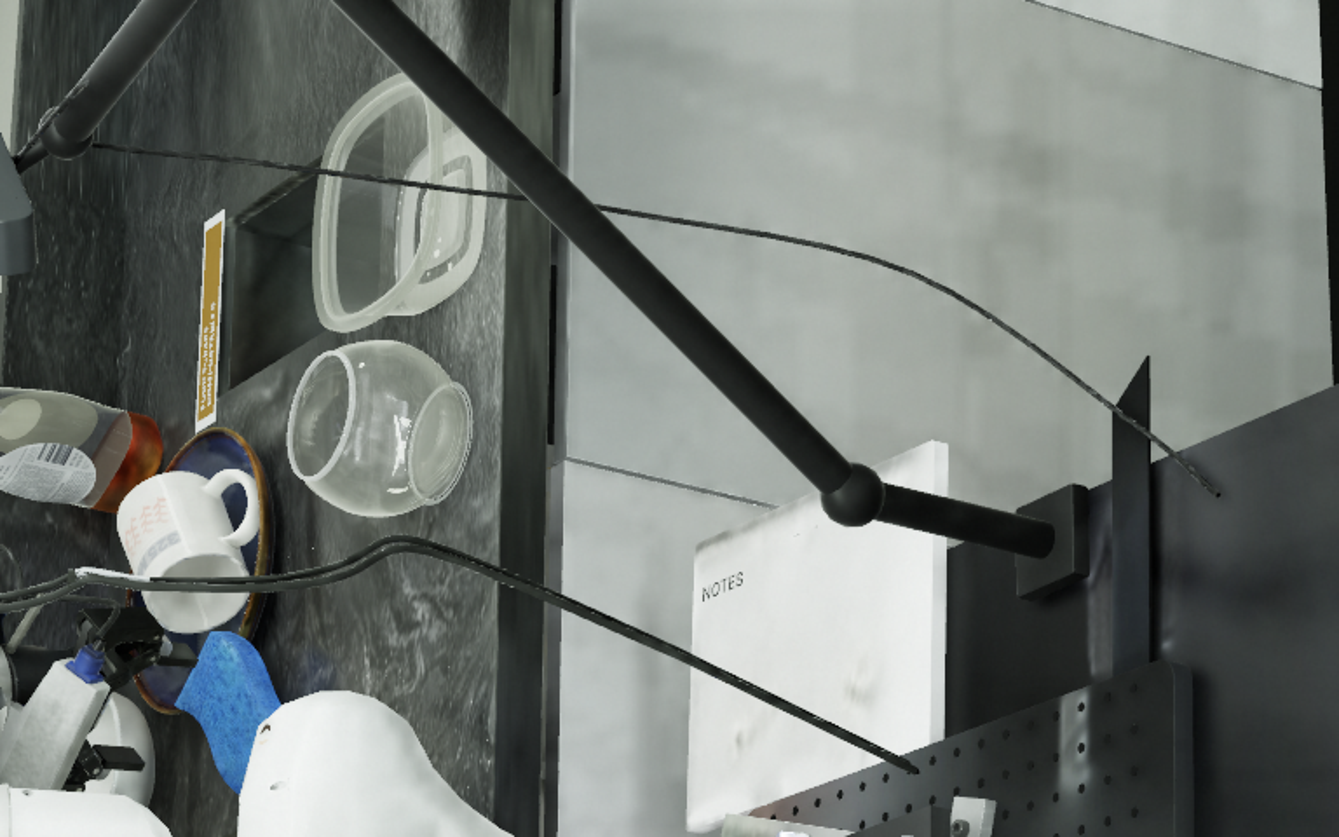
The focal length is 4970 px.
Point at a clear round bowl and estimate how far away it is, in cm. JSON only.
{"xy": [365, 452], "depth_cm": 342.6}
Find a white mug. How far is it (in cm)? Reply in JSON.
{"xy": [168, 527], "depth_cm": 368.7}
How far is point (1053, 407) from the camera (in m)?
3.737
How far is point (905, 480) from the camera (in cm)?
321.0
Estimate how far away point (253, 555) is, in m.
3.713
